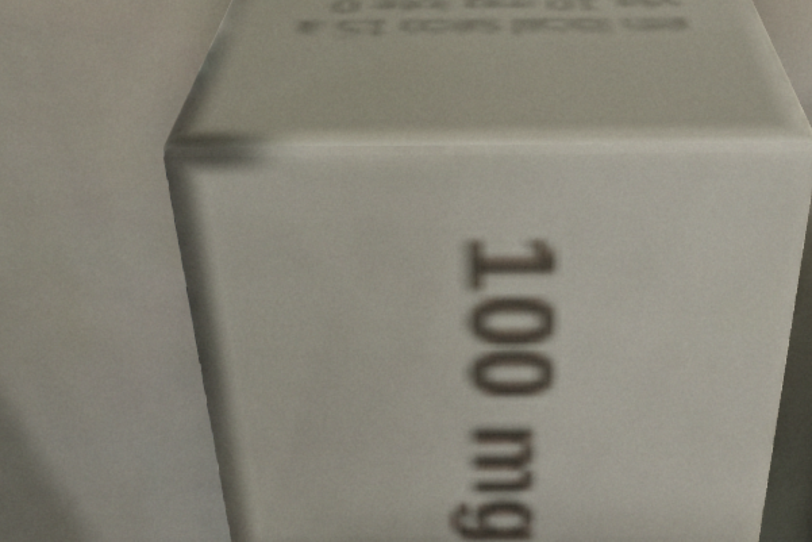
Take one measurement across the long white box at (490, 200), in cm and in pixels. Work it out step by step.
True span ≈ 3.3 cm
Edges: (170, 200), (810, 200)
Span in the image = 810 - 170 = 640 px
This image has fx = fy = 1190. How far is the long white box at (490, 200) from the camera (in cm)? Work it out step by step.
Distance = focal length · true span / span in the image = 1190 · 3.3 / 640 = 6.1 cm
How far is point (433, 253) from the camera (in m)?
0.063
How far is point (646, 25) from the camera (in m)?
0.071
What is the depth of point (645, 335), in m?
0.066
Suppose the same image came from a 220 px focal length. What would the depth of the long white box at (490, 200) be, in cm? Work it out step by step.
Distance = focal length · true span / span in the image = 220 · 3.3 / 640 = 1.1 cm
